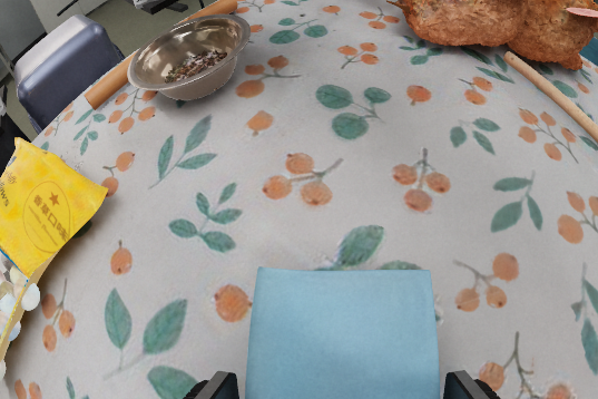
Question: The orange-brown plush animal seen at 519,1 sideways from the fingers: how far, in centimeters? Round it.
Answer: 19 centimeters to the right, approximately.

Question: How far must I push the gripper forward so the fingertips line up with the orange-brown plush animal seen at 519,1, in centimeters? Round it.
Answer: The orange-brown plush animal seen at 519,1: 11 centimeters.

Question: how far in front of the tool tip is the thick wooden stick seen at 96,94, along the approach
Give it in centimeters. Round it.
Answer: Looks like 13 centimeters.

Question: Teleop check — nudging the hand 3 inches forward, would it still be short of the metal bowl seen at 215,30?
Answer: Yes

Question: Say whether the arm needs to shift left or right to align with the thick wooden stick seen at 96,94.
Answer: Left for the thick wooden stick seen at 96,94.

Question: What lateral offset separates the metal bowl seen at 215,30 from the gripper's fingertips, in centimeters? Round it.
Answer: 14 centimeters to the left to line up with the metal bowl seen at 215,30.

